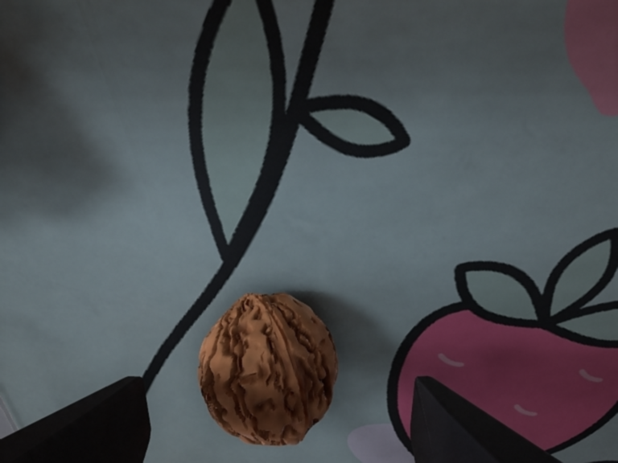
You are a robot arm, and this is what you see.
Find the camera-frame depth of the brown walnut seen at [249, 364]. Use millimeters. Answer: roughly 73 millimeters
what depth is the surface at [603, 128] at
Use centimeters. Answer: roughly 7.8 centimeters
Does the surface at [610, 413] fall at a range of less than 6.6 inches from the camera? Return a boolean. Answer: true
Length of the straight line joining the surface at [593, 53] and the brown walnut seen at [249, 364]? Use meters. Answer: roughly 0.085 meters
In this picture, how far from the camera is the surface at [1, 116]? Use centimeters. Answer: roughly 7.7 centimeters
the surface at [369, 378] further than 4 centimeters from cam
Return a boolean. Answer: true
